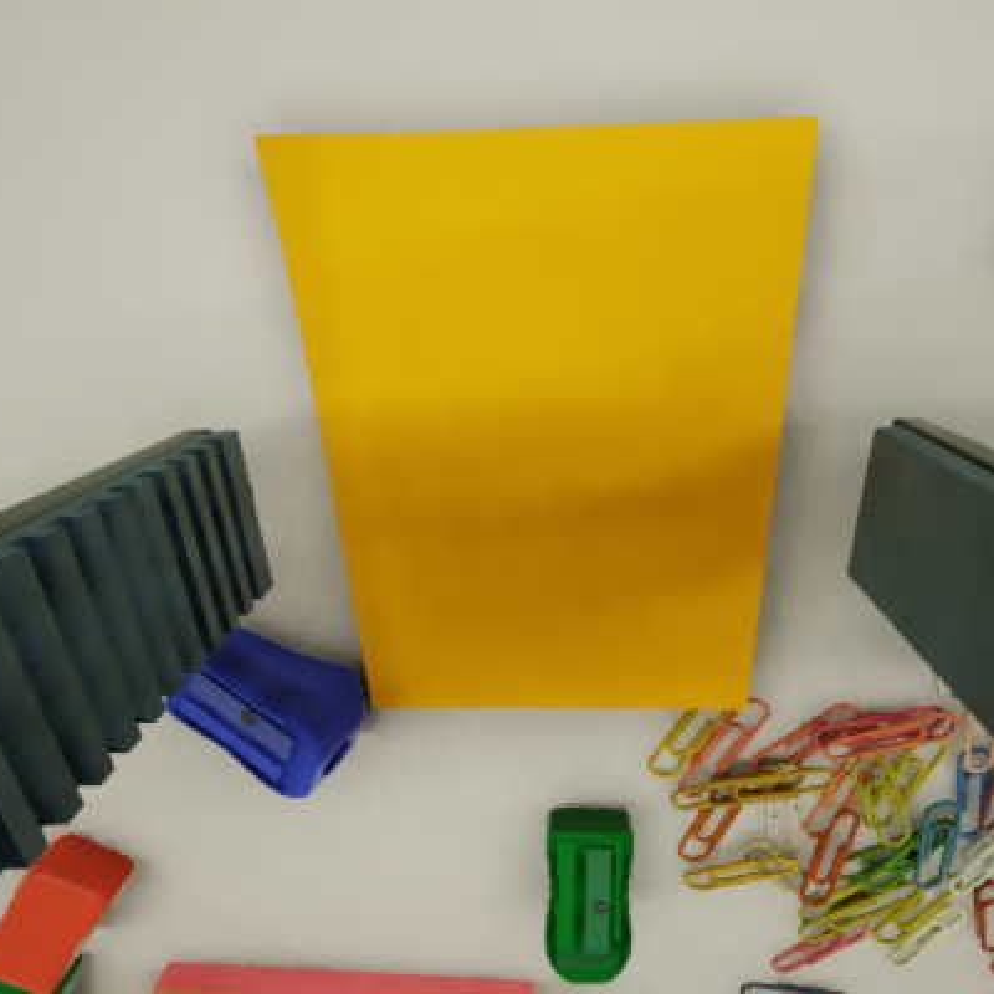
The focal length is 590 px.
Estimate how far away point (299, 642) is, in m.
0.121
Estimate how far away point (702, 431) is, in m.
0.096
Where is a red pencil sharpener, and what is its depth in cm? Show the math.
Location: (43, 945)
Endpoints: (14, 890), (89, 939)
Span in pixels = √((89 - 14)² + (939 - 890)²) = 90 px
True span ≈ 2.0 cm
Distance = focal length × true span / span in pixels = 590 × 2.0 / 90 = 13.1 cm
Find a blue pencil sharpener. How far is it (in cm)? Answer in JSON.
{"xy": [252, 709], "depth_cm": 10.9}
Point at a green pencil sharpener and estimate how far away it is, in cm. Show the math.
Location: (595, 868)
Endpoints: (547, 894), (628, 896)
Span in pixels = √((628 - 547)² + (896 - 894)²) = 81 px
True span ≈ 1.8 cm
Distance = focal length × true span / span in pixels = 590 × 1.8 / 81 = 13.1 cm
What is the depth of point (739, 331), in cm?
8.9
